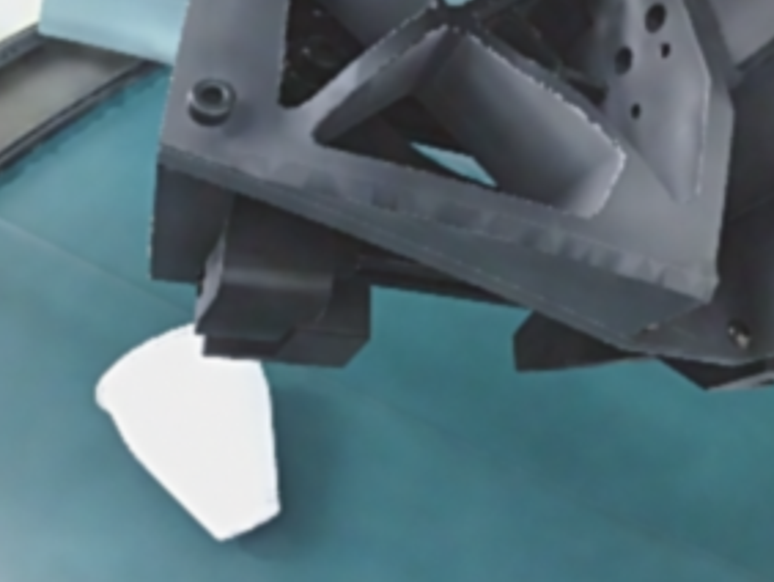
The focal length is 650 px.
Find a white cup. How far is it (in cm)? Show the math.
Position in the image: (215, 473)
Opposite edges: (140, 347), (277, 495)
Span in pixels = √((277 − 140)² + (495 − 347)²) = 202 px
Real span ≈ 8.4 cm
Distance from the camera = focal length × real span / span in pixels = 650 × 8.4 / 202 = 27.0 cm
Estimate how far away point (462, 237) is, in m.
0.069
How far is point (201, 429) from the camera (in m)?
0.252
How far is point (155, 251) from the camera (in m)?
0.086
